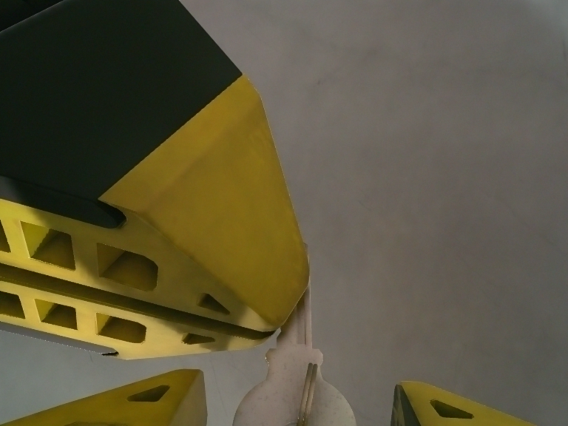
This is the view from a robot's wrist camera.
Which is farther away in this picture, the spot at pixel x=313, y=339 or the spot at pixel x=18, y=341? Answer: The spot at pixel x=18, y=341.
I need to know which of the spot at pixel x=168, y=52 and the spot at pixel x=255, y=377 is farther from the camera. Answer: The spot at pixel x=255, y=377.
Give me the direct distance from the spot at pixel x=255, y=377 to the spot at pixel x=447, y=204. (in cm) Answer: 13.1 centimeters.
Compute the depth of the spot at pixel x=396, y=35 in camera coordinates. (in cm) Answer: 26.0 centimeters.
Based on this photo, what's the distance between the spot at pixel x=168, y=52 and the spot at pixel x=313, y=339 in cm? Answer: 19.9 centimeters.
